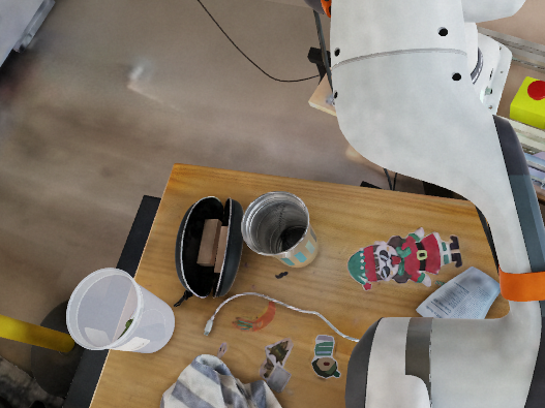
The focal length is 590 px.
What's the camera depth reading for the wooden block at 204,252 (inches)?
37.0 inches

What's the camera's distance to the spot at 288,126 (inches)?
83.5 inches

Can you measure the white charging cable at 210,323 to the translucent container at 107,319 (inches)?
6.3 inches

how far away is the white charging cable at 210,323 from the camera in this shot
[inches]
36.0 inches

how far away is the translucent container at 107,319 from the camera in this shot
[inches]
36.3 inches

closest to cam between the spot at 71,290 and the striped cup at 281,223?
The striped cup at 281,223

